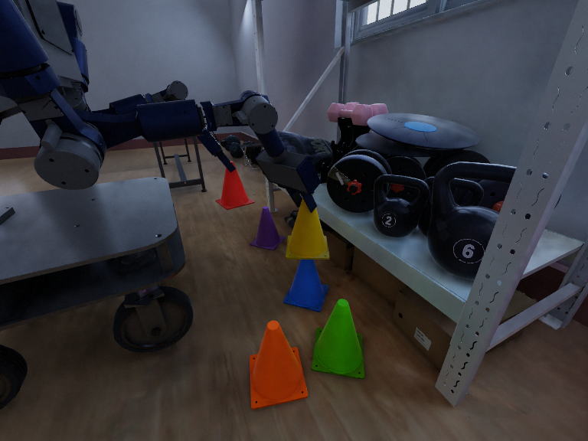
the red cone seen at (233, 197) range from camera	1.021 m
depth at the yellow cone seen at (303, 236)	0.714 m
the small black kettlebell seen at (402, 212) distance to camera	0.662 m
